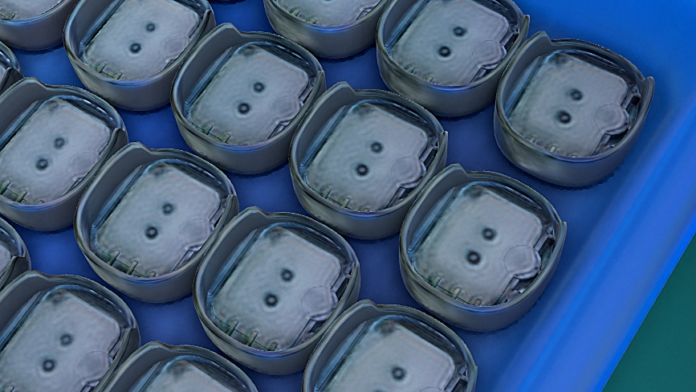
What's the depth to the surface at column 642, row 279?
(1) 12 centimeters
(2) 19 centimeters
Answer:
(2)
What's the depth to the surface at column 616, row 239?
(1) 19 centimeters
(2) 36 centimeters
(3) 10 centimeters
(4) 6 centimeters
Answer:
(1)
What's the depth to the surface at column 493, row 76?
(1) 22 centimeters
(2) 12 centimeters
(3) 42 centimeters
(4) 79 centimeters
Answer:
(1)
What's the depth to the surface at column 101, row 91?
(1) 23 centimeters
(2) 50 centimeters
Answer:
(1)
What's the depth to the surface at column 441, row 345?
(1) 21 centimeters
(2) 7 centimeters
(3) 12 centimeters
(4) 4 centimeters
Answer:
(1)
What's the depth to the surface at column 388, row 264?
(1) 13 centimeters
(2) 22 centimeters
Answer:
(2)
